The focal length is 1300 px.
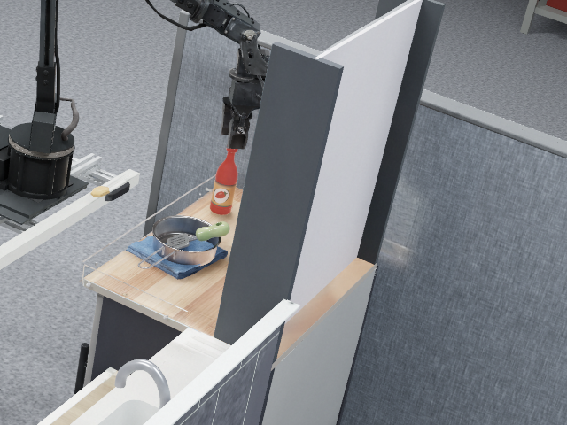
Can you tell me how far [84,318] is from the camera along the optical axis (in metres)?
2.74

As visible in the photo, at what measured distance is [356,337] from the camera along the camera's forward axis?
200.5 cm

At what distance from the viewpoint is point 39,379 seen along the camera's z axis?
2.53 meters

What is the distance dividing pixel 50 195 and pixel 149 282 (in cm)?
23.3

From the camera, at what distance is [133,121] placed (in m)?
3.64

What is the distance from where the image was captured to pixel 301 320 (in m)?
1.76

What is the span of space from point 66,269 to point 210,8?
1214 mm

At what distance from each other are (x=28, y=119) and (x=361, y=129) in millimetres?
1969

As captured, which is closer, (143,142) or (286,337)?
(286,337)

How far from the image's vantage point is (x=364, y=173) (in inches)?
71.62

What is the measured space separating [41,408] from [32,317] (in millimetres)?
305

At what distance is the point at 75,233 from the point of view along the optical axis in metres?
3.04

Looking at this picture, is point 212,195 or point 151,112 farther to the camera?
point 151,112

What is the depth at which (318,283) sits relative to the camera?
181.8cm

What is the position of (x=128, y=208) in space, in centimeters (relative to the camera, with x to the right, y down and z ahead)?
(-37.9, -1.0, 319.5)

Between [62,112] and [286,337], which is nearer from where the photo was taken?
[286,337]

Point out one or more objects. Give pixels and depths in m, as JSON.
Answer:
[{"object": "red sauce bottle", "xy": [226, 185], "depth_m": 1.954}, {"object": "blue cloth", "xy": [170, 268], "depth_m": 1.793}]

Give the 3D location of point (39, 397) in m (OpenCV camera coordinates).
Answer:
(-0.464, 0.353, 2.476)
